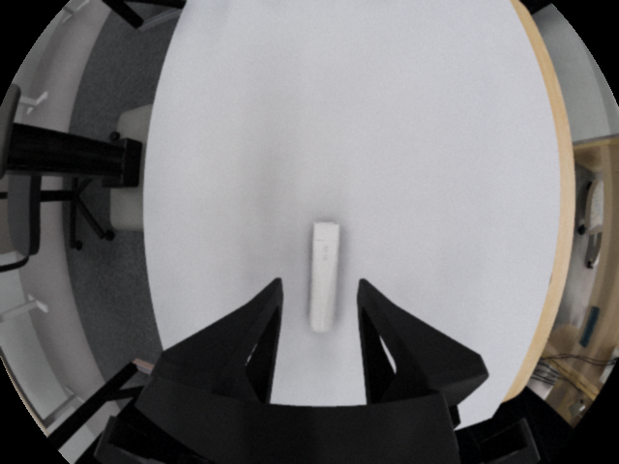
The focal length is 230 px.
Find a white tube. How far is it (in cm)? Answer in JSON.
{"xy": [322, 244], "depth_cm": 16.7}
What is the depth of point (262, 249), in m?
0.19
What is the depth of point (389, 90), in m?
0.17
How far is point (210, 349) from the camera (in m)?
0.05
